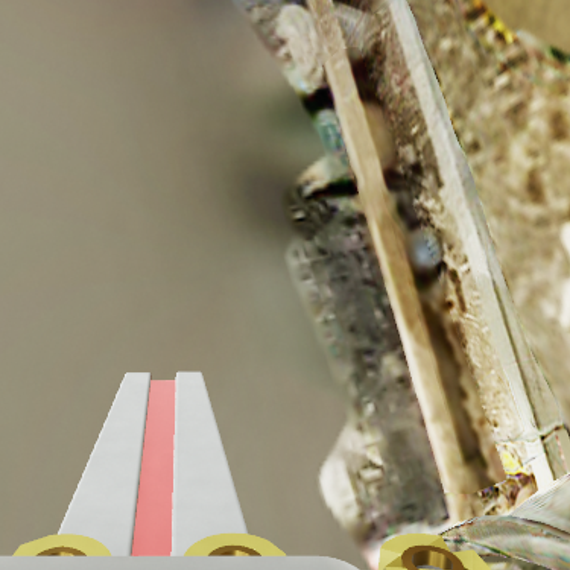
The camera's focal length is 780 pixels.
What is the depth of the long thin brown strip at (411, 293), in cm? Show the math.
Actual size: about 83.9 cm
Opposite edges: (332, 56), (477, 490)
Size in pixels = sqrt((477 - 332)^2 + (490 - 56)^2) = 458 px
Depth = focal length * actual size / size in pixels = 780 * 83.9 / 458 = 142.9 cm
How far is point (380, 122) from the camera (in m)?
1.490
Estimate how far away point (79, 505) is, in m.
0.098
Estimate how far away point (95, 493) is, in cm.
10.0
